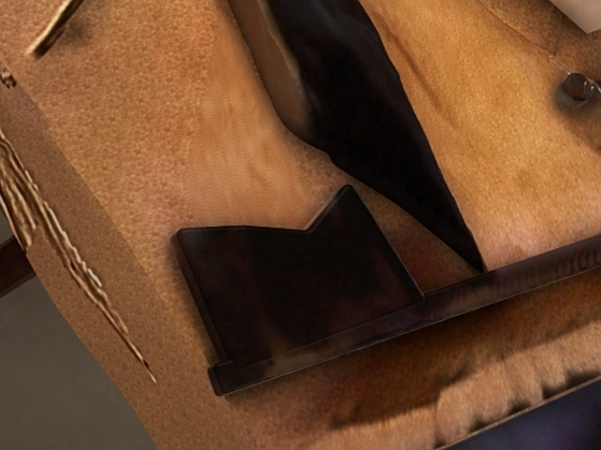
[request] Looking at this photo, what's the depth of the spot at column 435, row 310? (Unit: meters) Format: JSON
[reply] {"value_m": 1.82}
[request] the spot at column 337, row 286 further than 1 meter from cam
Format: JSON
[reply] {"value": true}
[request] I'd like the distance from the camera to the spot at column 564, row 445. (Unit: meters) Format: JSON
[reply] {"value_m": 1.78}
[request] the depth at the spot at column 520, row 90? (Unit: meters) Format: JSON
[reply] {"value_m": 1.91}
[request] distance camera the spot at column 126, row 391
(Unit: meters) Format: JSON
[reply] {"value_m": 1.92}
[request] Now find how far the spot at column 337, row 286 is from the spot at column 520, row 90. (Unit: meters) Format: JSON
[reply] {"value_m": 0.24}
